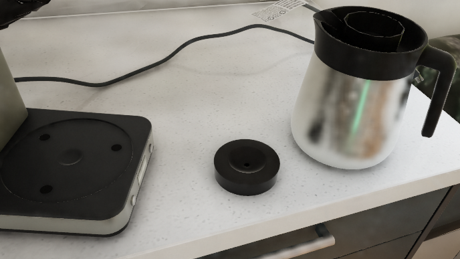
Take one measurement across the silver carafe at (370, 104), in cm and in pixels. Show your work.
True size ≈ 20.3 cm
Opposite edges: (357, 169), (391, 12)
Apparent size = √((391 - 357)² + (169 - 12)²) = 161 px
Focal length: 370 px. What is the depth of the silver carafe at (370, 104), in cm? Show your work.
Depth = focal length · true size / apparent size = 370 · 20.3 / 161 = 46.7 cm
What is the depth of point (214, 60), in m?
0.71
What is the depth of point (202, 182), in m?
0.48
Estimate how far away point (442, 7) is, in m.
1.19
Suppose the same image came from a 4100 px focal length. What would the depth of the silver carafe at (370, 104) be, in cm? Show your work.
Depth = focal length · true size / apparent size = 4100 · 20.3 / 161 = 517.0 cm
